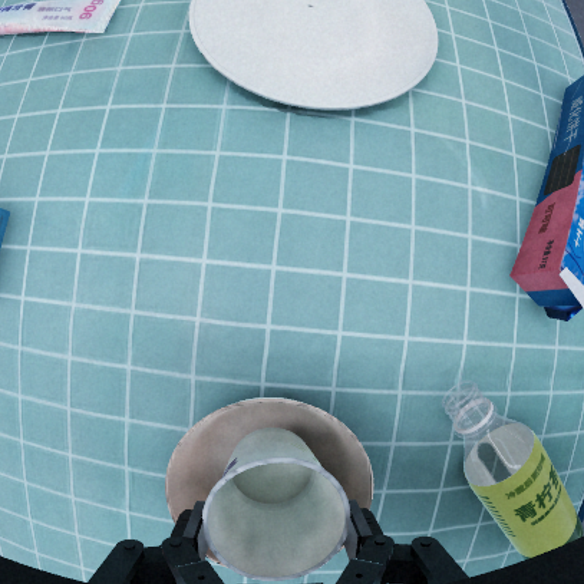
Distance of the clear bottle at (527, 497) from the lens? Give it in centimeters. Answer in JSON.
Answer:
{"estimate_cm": 19.2}
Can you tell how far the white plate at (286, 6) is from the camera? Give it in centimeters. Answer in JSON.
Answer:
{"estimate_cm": 25.5}
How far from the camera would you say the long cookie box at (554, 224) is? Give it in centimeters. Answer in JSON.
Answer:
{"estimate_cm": 22.4}
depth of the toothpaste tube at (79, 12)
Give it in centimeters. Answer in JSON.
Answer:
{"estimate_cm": 23.6}
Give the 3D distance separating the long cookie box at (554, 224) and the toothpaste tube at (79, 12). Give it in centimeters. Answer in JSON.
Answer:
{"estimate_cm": 43.5}
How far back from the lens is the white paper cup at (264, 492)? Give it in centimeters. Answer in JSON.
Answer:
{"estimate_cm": 22.5}
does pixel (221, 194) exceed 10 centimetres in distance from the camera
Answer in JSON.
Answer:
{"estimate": true}
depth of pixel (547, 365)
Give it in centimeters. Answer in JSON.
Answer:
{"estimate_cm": 25.6}
